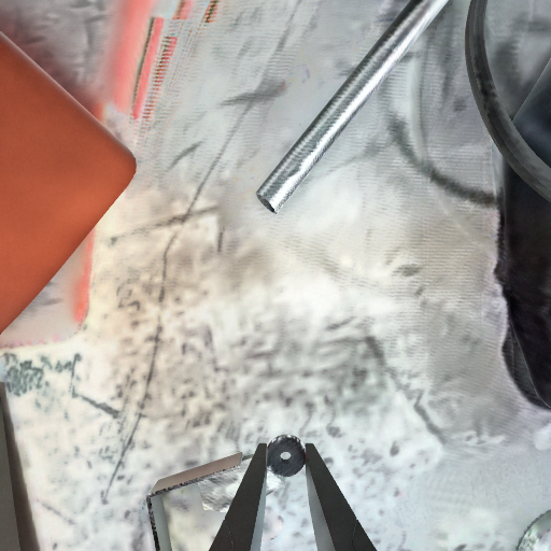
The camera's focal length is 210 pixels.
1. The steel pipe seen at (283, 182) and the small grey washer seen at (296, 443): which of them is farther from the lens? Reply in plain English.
The steel pipe is deeper.
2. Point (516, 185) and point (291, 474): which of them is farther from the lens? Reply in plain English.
Point (516, 185) is deeper.
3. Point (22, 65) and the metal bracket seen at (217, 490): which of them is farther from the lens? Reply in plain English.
The metal bracket seen at (217, 490) is deeper.
